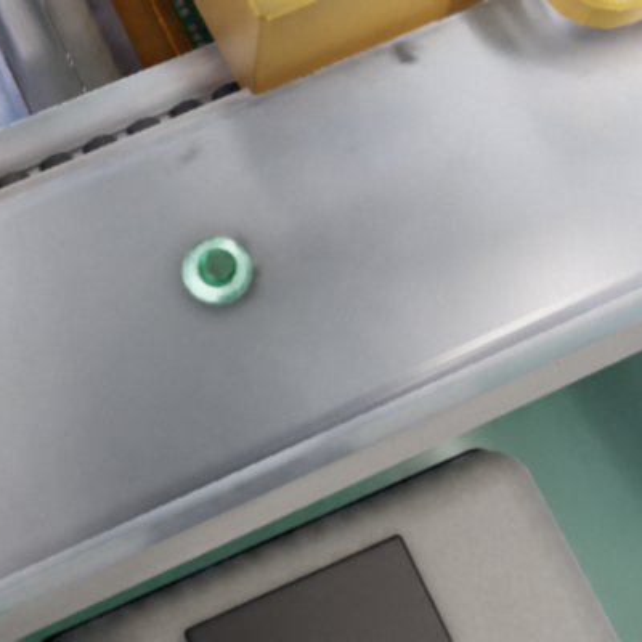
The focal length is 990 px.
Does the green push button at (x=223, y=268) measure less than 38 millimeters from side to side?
yes
